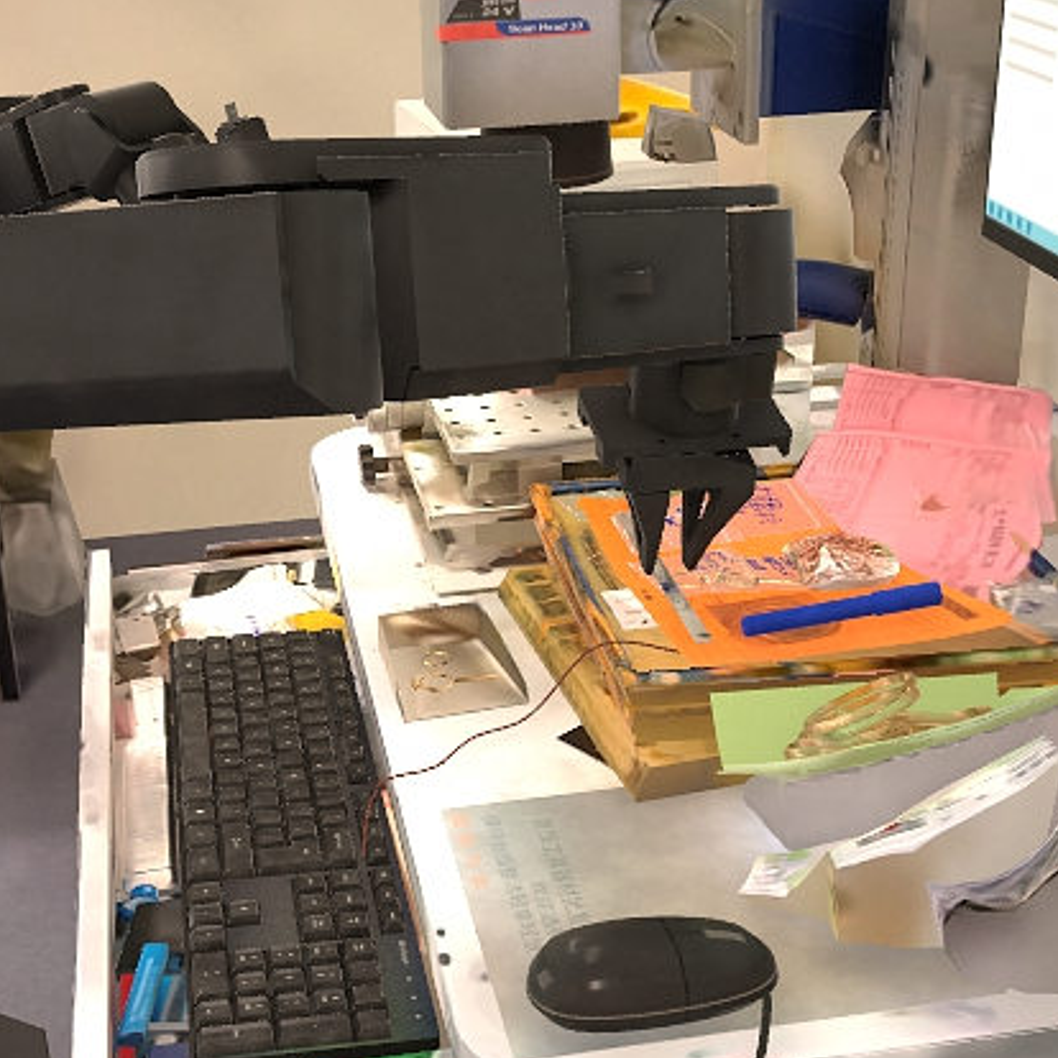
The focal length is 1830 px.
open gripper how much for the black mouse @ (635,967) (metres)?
That'd be about 0.048 metres.

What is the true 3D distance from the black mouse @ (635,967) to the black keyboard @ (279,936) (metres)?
About 0.232 metres, straight-line.

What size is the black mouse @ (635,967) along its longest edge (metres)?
About 0.111 metres.

